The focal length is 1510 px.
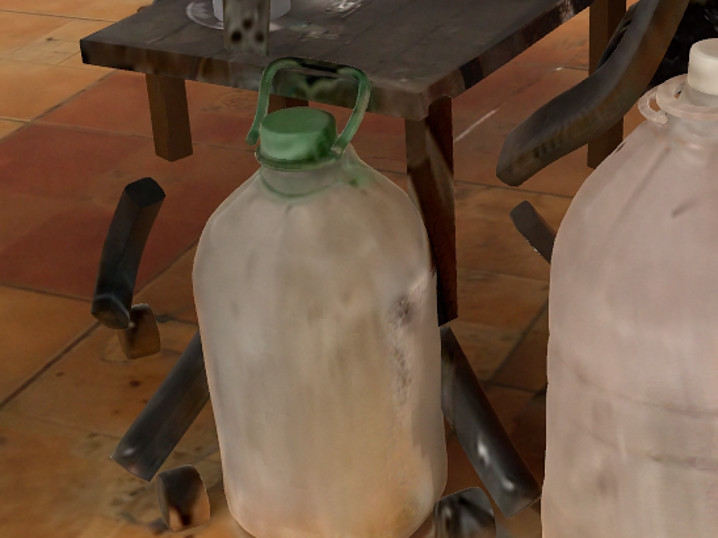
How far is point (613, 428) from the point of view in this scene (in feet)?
3.015

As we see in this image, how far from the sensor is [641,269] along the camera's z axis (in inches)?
34.10

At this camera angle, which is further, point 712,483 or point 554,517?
point 554,517

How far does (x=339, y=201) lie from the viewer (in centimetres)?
100.6

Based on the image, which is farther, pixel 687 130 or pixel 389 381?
pixel 389 381

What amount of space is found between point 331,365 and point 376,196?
4.68 inches

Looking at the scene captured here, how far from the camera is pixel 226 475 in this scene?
1125 millimetres

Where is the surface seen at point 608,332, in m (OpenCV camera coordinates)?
(0.147, 0.037, 0.889)

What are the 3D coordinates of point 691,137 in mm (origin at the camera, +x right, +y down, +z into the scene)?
(191, -76, 869)

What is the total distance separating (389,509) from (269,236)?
0.745 ft

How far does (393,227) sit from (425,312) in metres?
0.073

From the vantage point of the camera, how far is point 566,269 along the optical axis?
0.914 meters

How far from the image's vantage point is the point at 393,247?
1012 mm

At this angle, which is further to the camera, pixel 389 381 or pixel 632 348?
pixel 389 381

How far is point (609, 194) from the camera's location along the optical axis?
89.4 cm

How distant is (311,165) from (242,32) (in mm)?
118

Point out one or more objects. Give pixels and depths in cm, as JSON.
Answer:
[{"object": "translucent jug", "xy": [307, 416], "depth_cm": 104.1}, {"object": "grey metal strip", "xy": [240, 29], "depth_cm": 104.1}]

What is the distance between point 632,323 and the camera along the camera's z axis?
875 millimetres
